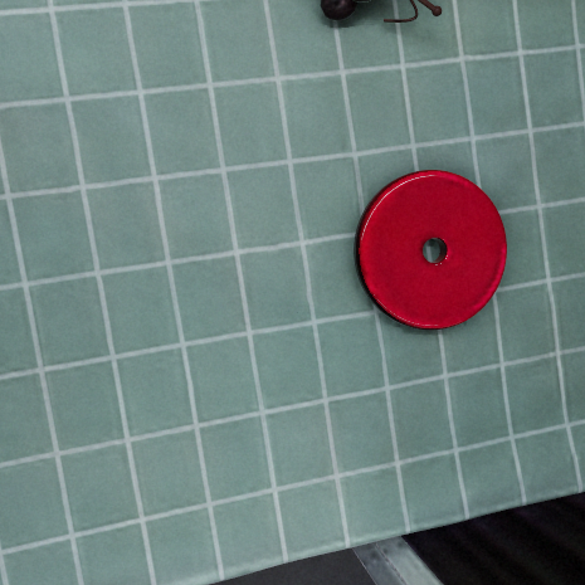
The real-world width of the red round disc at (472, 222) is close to 96 millimetres.
